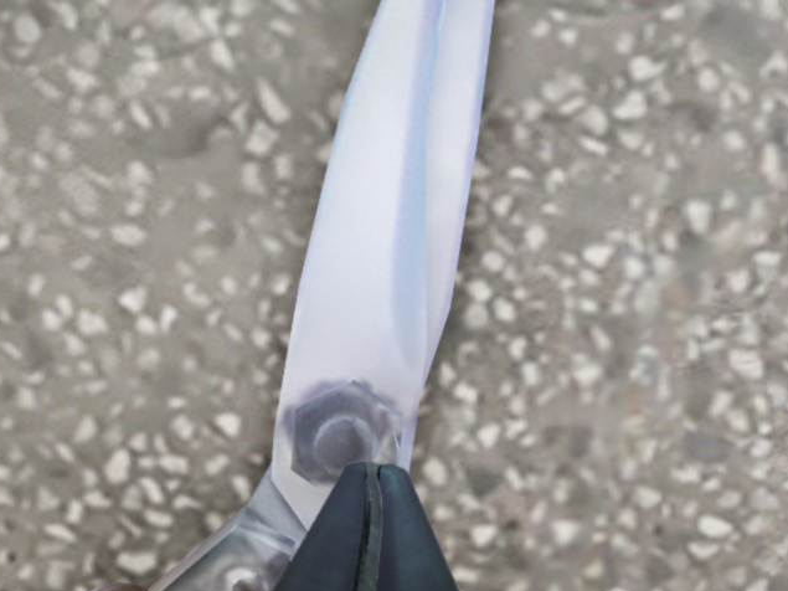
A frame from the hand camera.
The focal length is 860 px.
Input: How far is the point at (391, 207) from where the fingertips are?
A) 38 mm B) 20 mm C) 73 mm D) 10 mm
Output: A
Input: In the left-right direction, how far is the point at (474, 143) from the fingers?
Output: Right: 13 mm.
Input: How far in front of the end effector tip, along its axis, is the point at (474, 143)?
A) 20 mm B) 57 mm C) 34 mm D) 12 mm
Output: C
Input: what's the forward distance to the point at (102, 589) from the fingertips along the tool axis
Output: 10 mm.
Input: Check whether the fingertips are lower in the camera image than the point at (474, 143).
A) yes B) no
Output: A
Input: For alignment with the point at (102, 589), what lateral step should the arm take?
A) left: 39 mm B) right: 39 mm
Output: A
